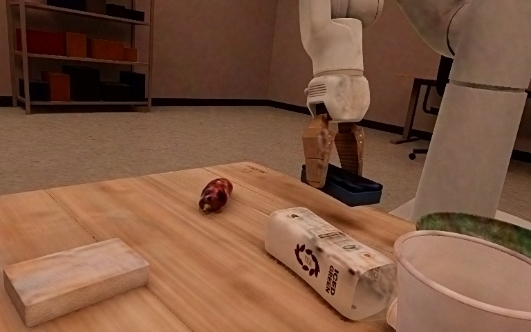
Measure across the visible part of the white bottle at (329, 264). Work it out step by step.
True size ~ 7.1 cm
Endpoints: (314, 289), (347, 235)
Size in pixels = sqrt((347 - 314)**2 + (289 - 235)**2) = 63 px
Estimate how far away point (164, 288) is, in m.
0.394
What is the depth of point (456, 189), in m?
0.812
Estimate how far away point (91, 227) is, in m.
0.505
